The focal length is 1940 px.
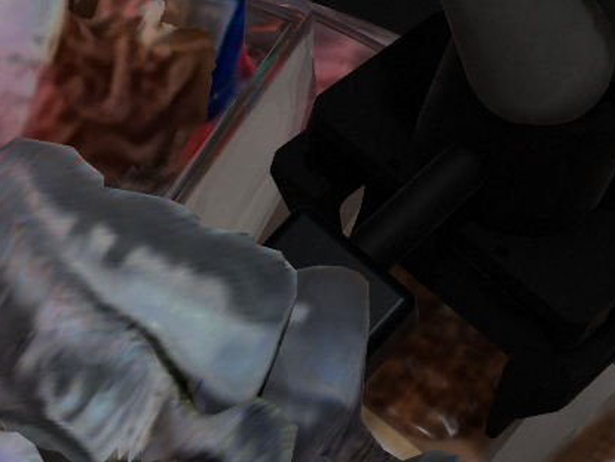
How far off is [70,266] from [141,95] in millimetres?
257

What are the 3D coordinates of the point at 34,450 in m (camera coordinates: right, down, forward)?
(-0.047, 0.038, 0.336)

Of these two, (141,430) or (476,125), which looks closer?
(141,430)

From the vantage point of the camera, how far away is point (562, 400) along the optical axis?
0.546 metres

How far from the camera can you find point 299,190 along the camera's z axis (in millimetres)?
575

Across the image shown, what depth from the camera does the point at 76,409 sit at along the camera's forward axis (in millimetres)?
369

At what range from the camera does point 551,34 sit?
19.15 inches

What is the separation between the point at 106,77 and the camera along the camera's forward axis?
2.008 feet

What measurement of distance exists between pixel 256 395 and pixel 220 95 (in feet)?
0.976

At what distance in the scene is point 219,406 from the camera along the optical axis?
0.362m

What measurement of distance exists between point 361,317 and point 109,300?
2.02 inches

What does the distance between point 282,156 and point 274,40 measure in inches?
4.27

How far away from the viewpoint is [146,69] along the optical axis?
2.025ft

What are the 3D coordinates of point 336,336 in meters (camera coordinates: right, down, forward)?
(0.006, 0.021, 0.383)

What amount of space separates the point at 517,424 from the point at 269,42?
6.35 inches

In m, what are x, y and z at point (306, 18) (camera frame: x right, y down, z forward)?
(0.000, -0.072, 0.662)

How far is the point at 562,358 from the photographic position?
539mm

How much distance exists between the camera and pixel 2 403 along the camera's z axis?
1.233 ft

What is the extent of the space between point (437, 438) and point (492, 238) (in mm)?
105
